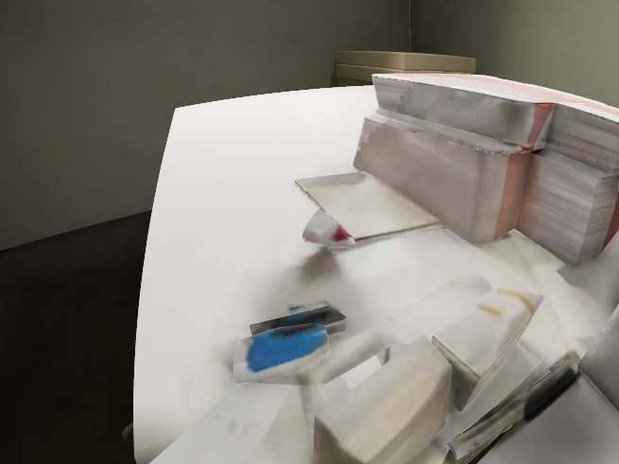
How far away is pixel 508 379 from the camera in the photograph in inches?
6.50

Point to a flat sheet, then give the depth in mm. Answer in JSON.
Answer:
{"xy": [357, 196], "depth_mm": 384}

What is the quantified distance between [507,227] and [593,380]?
0.601 feet

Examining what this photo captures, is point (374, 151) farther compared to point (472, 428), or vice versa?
point (374, 151)

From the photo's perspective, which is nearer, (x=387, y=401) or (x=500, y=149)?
(x=387, y=401)

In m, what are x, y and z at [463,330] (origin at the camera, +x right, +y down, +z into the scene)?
(0.077, 0.050, 0.153)

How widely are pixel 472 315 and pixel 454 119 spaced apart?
0.20m

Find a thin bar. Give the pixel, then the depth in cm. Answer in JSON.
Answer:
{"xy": [457, 451], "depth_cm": 13.1}

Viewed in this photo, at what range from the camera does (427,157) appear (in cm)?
32.7

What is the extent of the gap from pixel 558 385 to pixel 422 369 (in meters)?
0.10

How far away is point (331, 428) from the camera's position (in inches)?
4.66

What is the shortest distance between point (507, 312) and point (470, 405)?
5.5 centimetres

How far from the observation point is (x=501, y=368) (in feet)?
0.57

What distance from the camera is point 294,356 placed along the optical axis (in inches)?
7.20

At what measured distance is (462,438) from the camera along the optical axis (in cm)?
13.7

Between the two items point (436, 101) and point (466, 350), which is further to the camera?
point (436, 101)

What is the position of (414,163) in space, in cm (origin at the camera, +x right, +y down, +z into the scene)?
(11.4, -7.3, 34.9)

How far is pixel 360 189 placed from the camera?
400 mm

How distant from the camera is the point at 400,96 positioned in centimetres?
35.3
